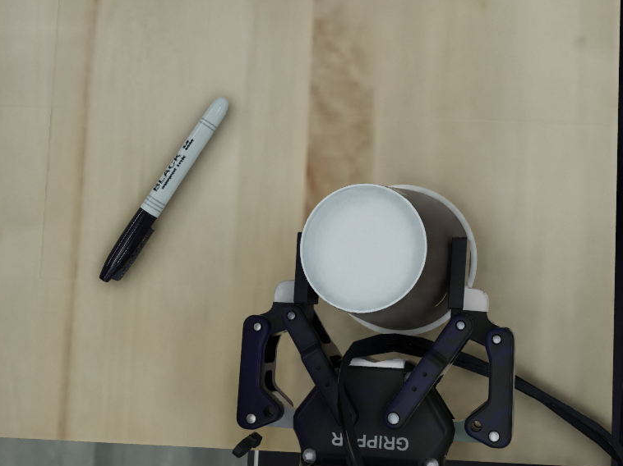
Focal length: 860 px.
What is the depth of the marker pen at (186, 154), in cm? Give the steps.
Real size ≈ 8.5 cm
Edges: (148, 212), (224, 98)
Apparent size = sqrt((224 - 148)^2 + (212 - 98)^2) = 137 px
Depth = focal length * real size / apparent size = 860 * 8.5 / 137 = 53.4 cm
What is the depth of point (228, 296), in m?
0.54
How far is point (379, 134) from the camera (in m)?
0.54
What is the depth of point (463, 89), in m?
0.54
